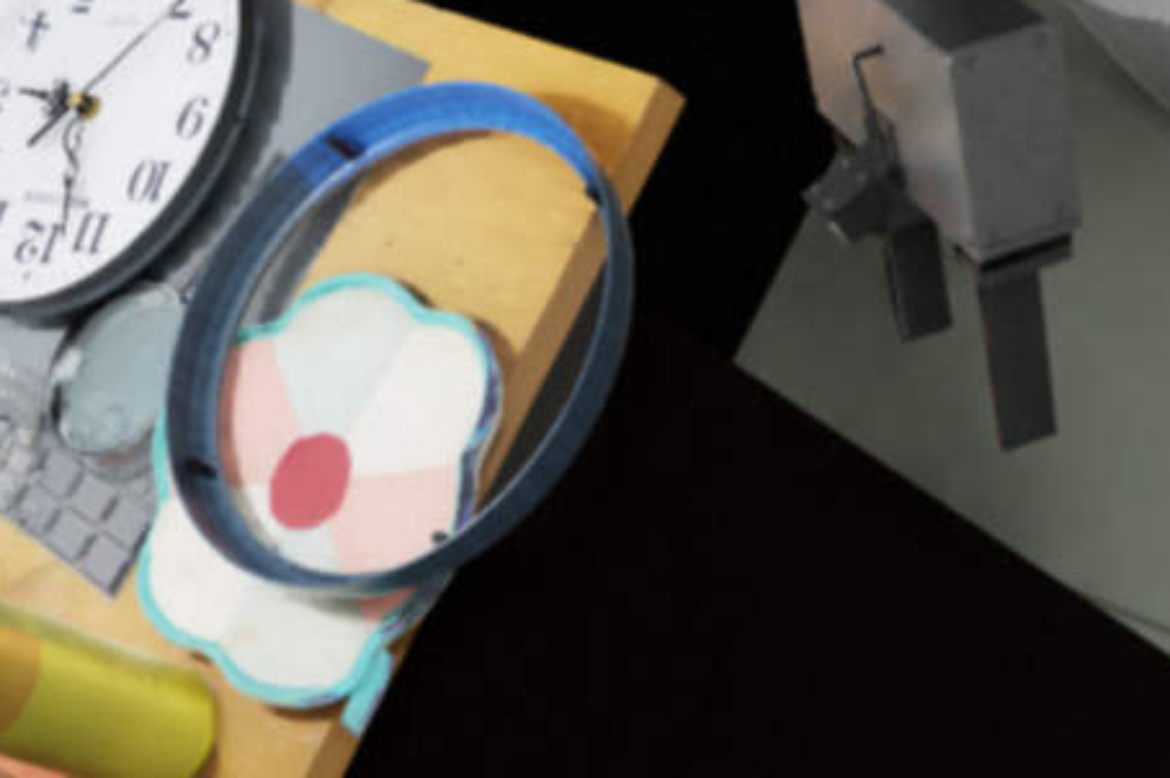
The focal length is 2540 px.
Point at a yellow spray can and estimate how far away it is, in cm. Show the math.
Pixel: (76, 732)
Endpoints: (66, 775), (112, 638)
Size in the image = √((112 − 66)² + (775 − 638)²) = 145 px
Physical size ≈ 6.5 cm
Distance from the camera = focal length × physical size / size in the image = 2540 × 6.5 / 145 = 113.9 cm
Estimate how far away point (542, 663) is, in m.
1.315
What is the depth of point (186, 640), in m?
1.212
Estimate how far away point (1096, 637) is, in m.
1.743
